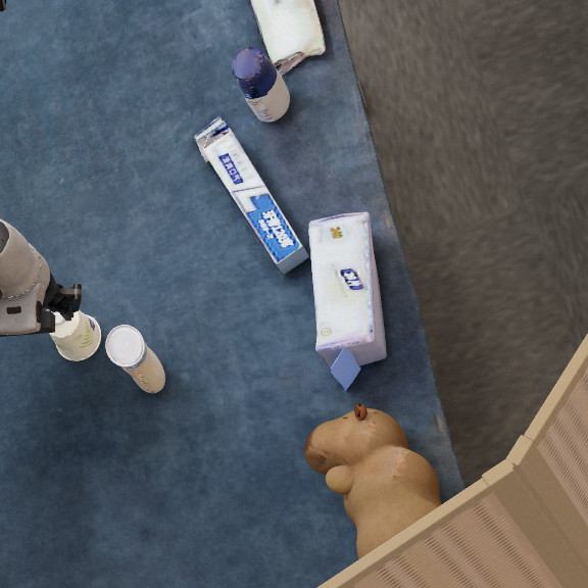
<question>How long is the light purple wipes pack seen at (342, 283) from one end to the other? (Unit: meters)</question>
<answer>0.24</answer>
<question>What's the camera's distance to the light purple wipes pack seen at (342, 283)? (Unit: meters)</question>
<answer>4.39</answer>
